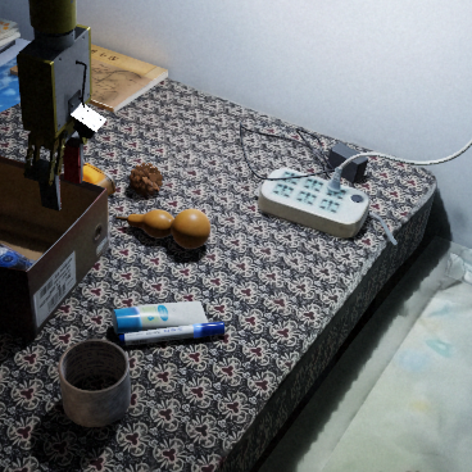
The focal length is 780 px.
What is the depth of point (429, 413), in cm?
107.6
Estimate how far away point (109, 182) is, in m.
1.198
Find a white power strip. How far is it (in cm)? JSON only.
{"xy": [337, 221], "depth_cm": 115.7}
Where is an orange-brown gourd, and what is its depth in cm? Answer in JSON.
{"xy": [182, 230], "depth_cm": 109.4}
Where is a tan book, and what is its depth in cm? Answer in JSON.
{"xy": [119, 75], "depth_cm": 149.6}
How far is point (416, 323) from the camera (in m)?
1.208
